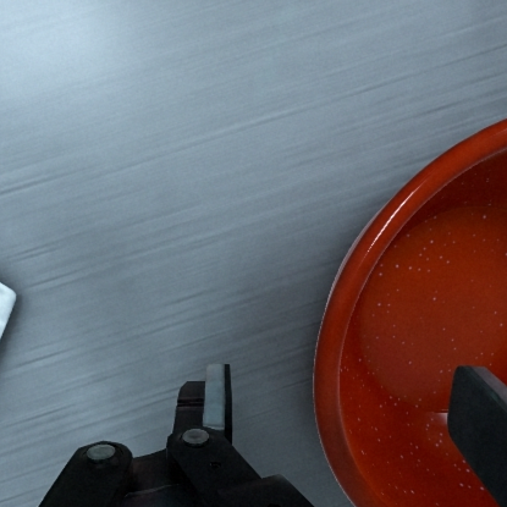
<question>How far sideways must you move the gripper to be aligned with the spot at (144, 262)?</question>
<answer>left 61 mm</answer>
<question>How far sideways must you move the gripper to be aligned with the spot at (423, 38)?</question>
<answer>right 41 mm</answer>
<question>How far sideways must you move the gripper to be aligned with the spot at (153, 323)?</question>
<answer>left 59 mm</answer>
<question>Up-down offset from the TCP line to the spot at (423, 38), per the wrist camera?</question>
<answer>up 100 mm</answer>
<question>What's the forward offset of the spot at (153, 323) from the fingertips along the tool axis?</question>
<answer>66 mm</answer>
<question>How far above or below the gripper's pointing line is the spot at (144, 262) in the wrist camera image?</question>
<answer>up 19 mm</answer>
